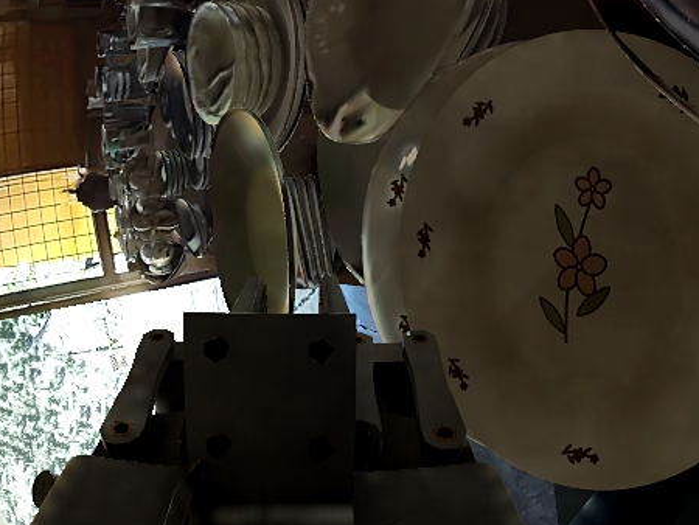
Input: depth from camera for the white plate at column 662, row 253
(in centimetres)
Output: Roughly 14.6 centimeters.
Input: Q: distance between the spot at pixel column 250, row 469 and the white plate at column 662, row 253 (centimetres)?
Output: Roughly 16.4 centimeters.
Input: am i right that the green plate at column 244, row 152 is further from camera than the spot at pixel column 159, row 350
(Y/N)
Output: Y.
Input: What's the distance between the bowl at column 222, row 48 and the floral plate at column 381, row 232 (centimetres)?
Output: Roughly 26.5 centimeters.
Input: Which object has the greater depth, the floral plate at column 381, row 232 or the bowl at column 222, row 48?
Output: The bowl.
